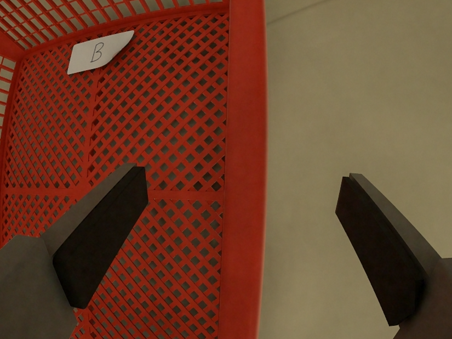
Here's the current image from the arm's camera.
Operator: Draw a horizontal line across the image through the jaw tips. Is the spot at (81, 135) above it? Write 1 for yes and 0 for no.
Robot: 1
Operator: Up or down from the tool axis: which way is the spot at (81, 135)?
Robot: down
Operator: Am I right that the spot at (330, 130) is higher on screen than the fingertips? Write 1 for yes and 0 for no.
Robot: 1
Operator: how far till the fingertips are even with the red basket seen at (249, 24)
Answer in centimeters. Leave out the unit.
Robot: 3.2
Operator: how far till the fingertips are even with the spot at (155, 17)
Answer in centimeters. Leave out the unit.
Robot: 15.9
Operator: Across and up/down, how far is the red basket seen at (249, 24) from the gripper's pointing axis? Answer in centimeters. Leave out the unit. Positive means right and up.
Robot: (0.1, 5.1)
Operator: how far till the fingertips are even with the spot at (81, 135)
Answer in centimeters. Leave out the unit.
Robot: 11.8
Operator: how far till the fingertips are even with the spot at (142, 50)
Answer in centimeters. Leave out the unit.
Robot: 14.5
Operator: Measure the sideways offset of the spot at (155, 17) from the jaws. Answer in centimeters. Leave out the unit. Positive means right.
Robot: -7.2
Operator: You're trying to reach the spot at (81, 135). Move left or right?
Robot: left
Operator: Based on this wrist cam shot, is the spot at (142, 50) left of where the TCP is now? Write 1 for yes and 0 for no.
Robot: 1
